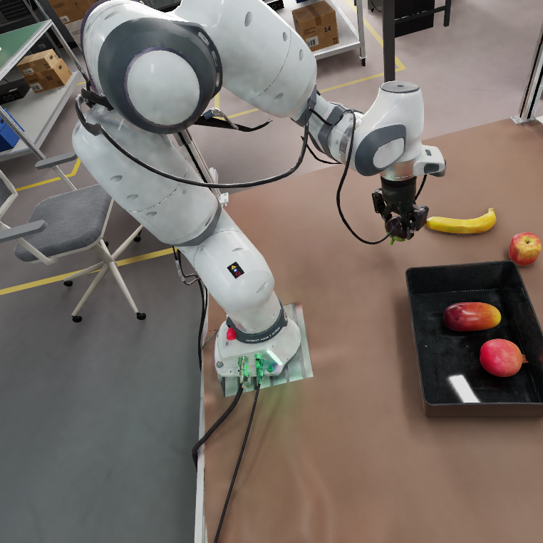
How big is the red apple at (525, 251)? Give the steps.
Actual span: about 8.4 cm
Endpoints: (525, 232), (525, 265)
Span in the image = 265 - 232 = 33 px
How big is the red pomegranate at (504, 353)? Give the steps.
Actual span: about 7.8 cm
Endpoints: (486, 370), (515, 344)
Span in the image = sqrt((515 - 486)^2 + (370 - 344)^2) = 39 px
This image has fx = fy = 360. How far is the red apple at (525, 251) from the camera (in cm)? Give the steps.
Depth = focal length * actual span / span in the image = 360 * 8.4 / 33 = 91.6 cm
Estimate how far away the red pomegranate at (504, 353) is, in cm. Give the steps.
Depth = focal length * actual span / span in the image = 360 * 7.8 / 39 = 72.0 cm
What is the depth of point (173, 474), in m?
1.49
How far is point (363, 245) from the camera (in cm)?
106.7
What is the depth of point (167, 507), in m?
1.42
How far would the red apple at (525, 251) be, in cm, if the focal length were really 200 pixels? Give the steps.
Depth = focal length * actual span / span in the image = 200 * 8.4 / 33 = 50.9 cm
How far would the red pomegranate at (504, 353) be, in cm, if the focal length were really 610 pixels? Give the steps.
Depth = focal length * actual span / span in the image = 610 * 7.8 / 39 = 122.0 cm
